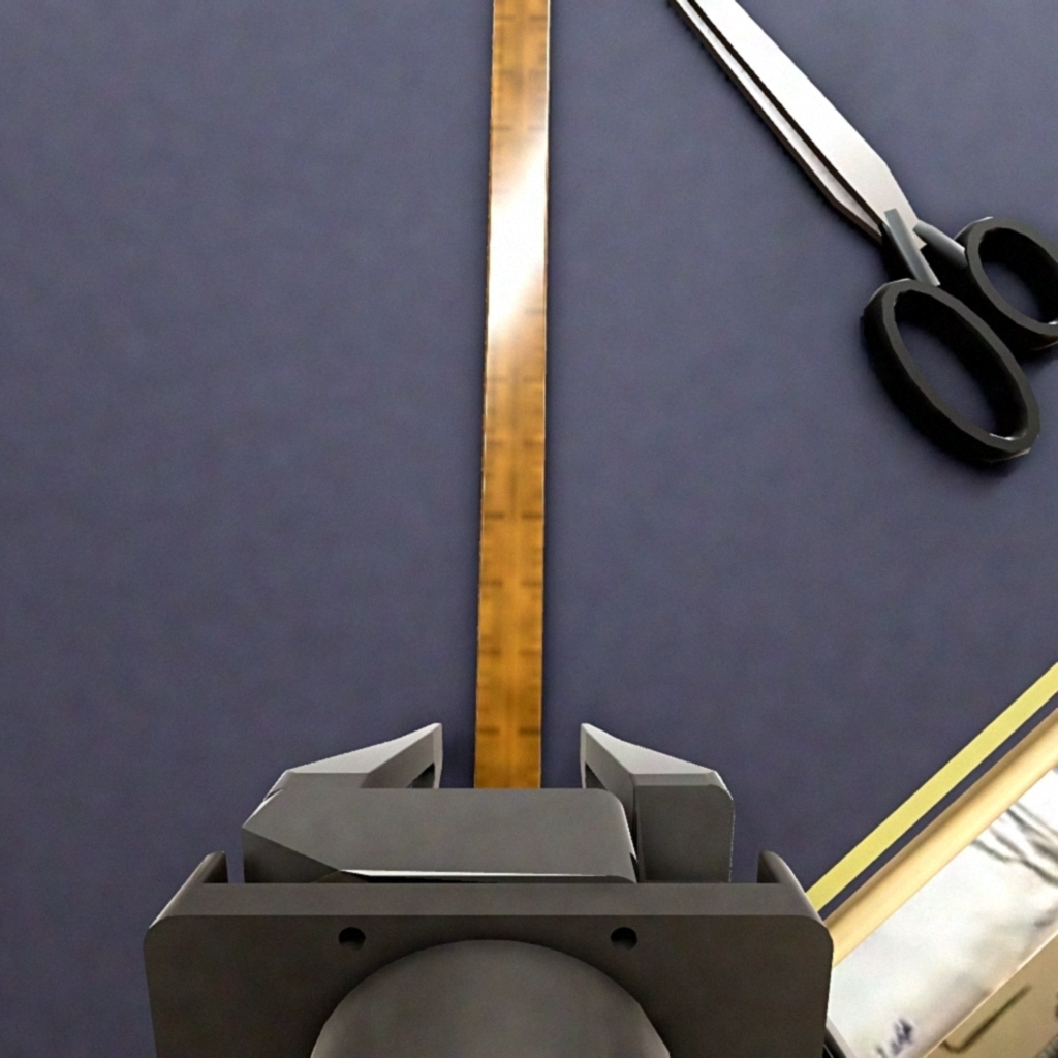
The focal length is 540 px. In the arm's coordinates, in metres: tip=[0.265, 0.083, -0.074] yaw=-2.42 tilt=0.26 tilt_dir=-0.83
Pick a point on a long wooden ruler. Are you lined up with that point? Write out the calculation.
Long wooden ruler: at (511, 694)
Spot straight below the gripper: (511, 737)
Error right in the picture ≈ 0.001 m
Error up in the picture ≈ 0.014 m
Picture right, in the arm's axes = (cos(yaw), sin(yaw)) = (cos(-2.42), sin(-2.42)) = (-0.751, -0.661)
Picture up, in the arm's axes = (-sin(yaw), cos(yaw)) = (0.661, -0.751)
Move = error right × picture right + error up × picture up = 0.001 × (-0.751, -0.661) + 0.014 × (0.661, -0.751) = (0.009, -0.011) m
New position = tip + move = (0.265, 0.083) + (0.009, -0.011) = (0.274, 0.072) m
Length of the move = √(0.009² + (-0.011)²) = 0.014 m
Lined up (within 0.02 m)? 0.014 < 0.02, so yes
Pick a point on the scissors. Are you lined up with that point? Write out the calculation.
Scissors: at (815, 147)
Spot straight below the gripper: (511, 737)
Error right in the picture ≈ 0.118 m
Error up in the picture ≈ 0.223 m
Picture right, in the arm's axes = (cos(yaw), sin(yaw)) = (cos(-2.42), sin(-2.42)) = (-0.751, -0.661)
Picture up, in the arm's axes = (-sin(yaw), cos(yaw)) = (0.661, -0.751)
Move = error right × picture right + error up × picture up = 0.118 × (-0.751, -0.661) + 0.223 × (0.661, -0.751) = (0.059, -0.245) m
New position = tip + move = (0.265, 0.083) + (0.059, -0.245) = (0.324, -0.162) m
Length of the move = √(0.059² + (-0.245)²) = 0.252 m
Lined up (within 0.02 m)? 0.252 ≥ 0.02, so no
